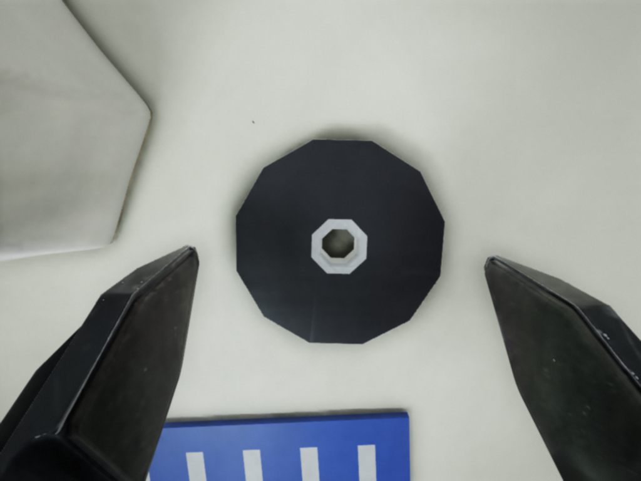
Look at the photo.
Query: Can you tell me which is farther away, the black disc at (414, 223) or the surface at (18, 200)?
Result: the black disc at (414, 223)
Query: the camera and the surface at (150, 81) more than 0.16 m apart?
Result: no
